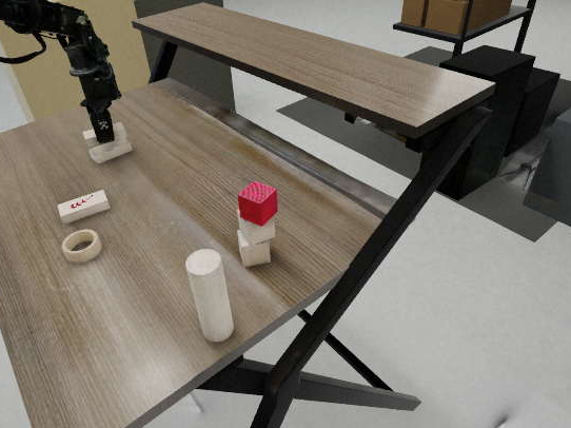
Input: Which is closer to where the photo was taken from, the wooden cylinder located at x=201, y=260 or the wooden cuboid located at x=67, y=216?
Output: the wooden cylinder
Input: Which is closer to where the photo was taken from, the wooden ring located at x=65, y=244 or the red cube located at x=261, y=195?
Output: the red cube
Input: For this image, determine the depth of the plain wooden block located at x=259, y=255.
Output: roughly 453 mm
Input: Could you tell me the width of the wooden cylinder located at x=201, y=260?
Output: roughly 29 mm
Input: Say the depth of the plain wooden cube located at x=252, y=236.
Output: roughly 434 mm
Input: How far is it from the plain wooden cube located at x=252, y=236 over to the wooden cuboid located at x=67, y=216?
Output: roughly 260 mm
